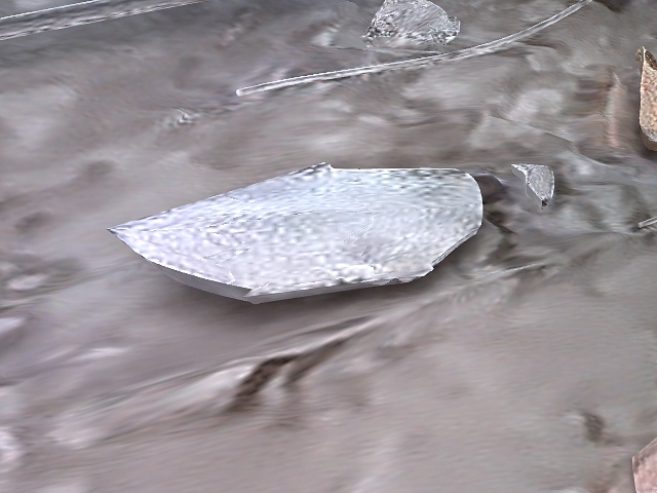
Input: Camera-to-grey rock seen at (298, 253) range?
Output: Approximately 598 mm
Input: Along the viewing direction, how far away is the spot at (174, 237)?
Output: Approximately 604 mm
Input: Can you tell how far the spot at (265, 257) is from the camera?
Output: Approximately 599 mm
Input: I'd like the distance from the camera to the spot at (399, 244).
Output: Approximately 601 mm
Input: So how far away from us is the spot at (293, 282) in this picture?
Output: Approximately 593 mm
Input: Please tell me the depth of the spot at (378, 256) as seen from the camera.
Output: Approximately 598 mm
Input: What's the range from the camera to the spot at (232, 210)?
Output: Approximately 612 mm
